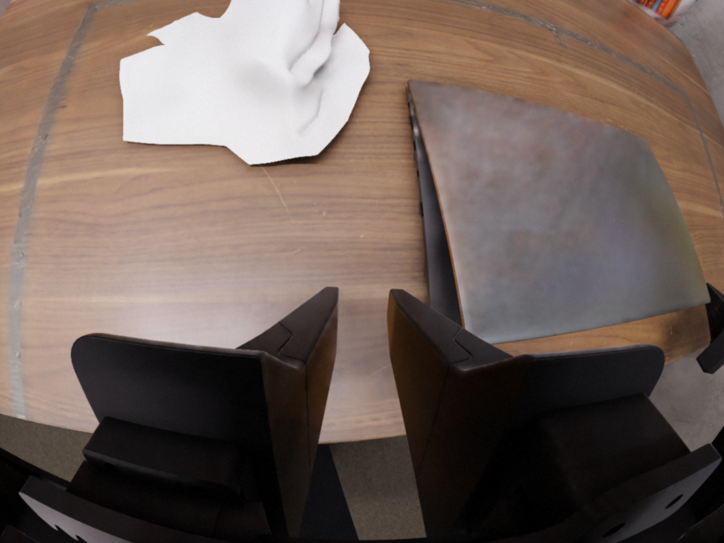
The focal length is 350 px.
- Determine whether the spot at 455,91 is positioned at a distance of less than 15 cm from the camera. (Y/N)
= N.
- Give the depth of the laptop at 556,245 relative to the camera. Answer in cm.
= 24.0
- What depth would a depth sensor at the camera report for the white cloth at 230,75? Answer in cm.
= 23.0
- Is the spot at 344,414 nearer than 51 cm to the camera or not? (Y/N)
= Y.
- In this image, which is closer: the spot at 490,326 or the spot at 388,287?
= spot at 490,326
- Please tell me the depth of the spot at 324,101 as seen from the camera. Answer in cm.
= 26.2
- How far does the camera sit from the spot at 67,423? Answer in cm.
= 20.0
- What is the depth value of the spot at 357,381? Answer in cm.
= 25.3
